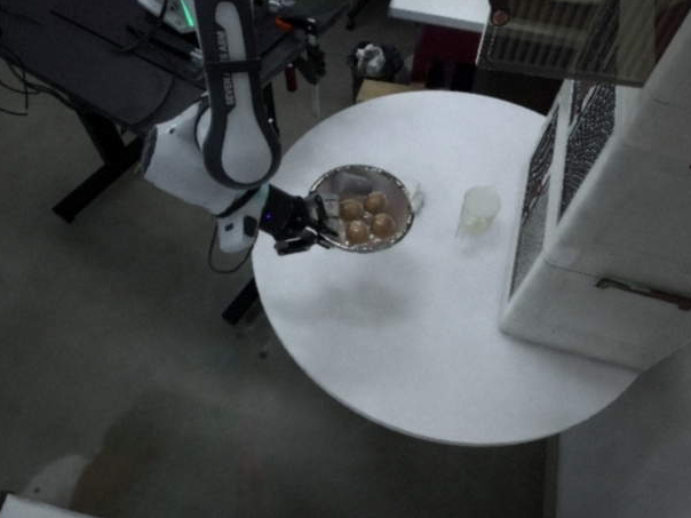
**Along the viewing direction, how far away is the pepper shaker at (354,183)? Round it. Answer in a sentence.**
In camera coordinates, the pepper shaker at (354,183) has a depth of 0.98m.

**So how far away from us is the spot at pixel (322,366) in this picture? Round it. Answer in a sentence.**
The spot at pixel (322,366) lies at roughly 1.00m from the camera.

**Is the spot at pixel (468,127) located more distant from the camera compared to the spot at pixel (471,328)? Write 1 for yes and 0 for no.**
1

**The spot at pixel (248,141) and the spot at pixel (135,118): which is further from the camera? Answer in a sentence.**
Of the spot at pixel (248,141) and the spot at pixel (135,118), the more distant from the viewpoint is the spot at pixel (135,118).

